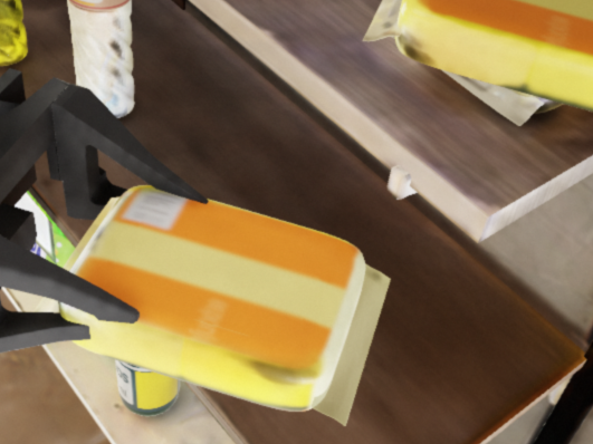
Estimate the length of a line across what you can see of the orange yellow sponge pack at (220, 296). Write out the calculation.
True span ≈ 12.8 cm
Edge pixels: (73, 252), (370, 342)
Apparent span = sqrt((370 - 73)^2 + (342 - 252)^2) = 310 px
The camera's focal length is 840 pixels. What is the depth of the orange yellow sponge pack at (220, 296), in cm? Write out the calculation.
Depth = focal length * true span / apparent span = 840 * 12.8 / 310 = 34.7 cm
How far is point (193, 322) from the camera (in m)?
0.327
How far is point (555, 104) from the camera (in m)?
0.384
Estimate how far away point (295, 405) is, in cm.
33.2
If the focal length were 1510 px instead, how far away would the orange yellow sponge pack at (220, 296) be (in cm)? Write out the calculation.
Depth = focal length * true span / apparent span = 1510 * 12.8 / 310 = 62.3 cm
